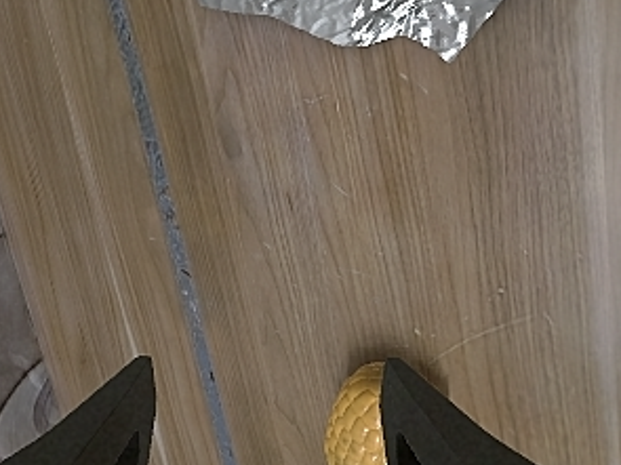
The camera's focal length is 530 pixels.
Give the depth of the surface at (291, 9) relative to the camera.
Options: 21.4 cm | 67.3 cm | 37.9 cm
37.9 cm

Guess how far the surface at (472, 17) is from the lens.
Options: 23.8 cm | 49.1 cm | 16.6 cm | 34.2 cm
34.2 cm

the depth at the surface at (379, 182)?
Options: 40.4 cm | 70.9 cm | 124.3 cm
40.4 cm

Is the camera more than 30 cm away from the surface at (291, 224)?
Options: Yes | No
Yes

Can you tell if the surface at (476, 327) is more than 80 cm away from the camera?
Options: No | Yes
No

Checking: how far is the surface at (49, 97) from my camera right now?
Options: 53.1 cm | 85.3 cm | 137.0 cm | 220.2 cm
53.1 cm

